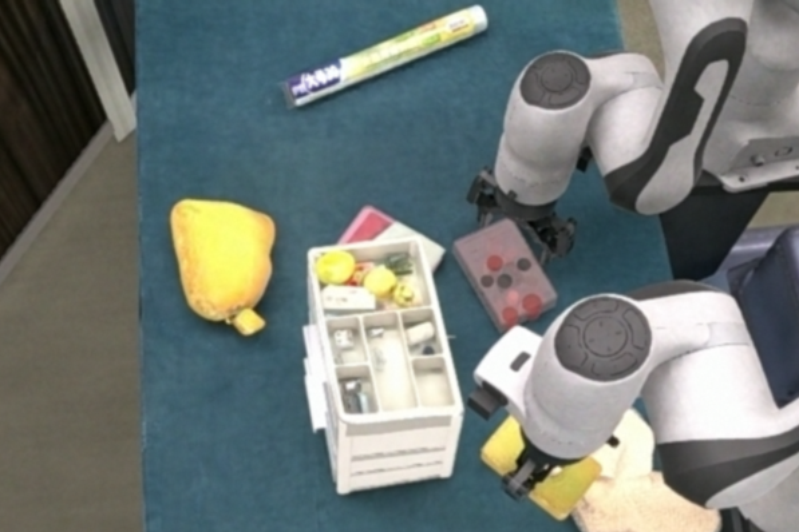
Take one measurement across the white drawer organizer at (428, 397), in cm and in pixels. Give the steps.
Real span ≈ 16.2 cm
Edge pixels: (306, 373), (450, 354)
Span in pixels = √((450 - 306)² + (373 - 354)²) = 145 px
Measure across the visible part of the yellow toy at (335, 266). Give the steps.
Real span ≈ 4.1 cm
Edge pixels: (321, 281), (348, 254)
Span in pixels = √((348 - 321)² + (281 - 254)²) = 38 px
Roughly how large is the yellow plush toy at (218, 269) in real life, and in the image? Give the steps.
Real span ≈ 15.5 cm
Edge pixels: (214, 320), (224, 202)
Span in pixels = √((224 - 214)² + (320 - 202)²) = 118 px
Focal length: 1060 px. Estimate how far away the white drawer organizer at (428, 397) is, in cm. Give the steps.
Distance = focal length · real span / span in pixels = 1060 · 16.2 / 145 = 118.4 cm
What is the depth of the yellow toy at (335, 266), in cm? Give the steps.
Distance = focal length · real span / span in pixels = 1060 · 4.1 / 38 = 114.4 cm
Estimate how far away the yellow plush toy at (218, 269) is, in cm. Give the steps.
Distance = focal length · real span / span in pixels = 1060 · 15.5 / 118 = 139.2 cm
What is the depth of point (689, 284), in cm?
85.5
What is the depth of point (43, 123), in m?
2.05
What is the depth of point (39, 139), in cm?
206.1
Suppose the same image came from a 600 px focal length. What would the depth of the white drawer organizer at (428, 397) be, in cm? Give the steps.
Distance = focal length · real span / span in pixels = 600 · 16.2 / 145 = 67.0 cm
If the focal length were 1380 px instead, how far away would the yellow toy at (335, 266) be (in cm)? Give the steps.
Distance = focal length · real span / span in pixels = 1380 · 4.1 / 38 = 148.9 cm
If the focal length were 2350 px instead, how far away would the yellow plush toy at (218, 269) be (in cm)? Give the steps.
Distance = focal length · real span / span in pixels = 2350 · 15.5 / 118 = 308.7 cm
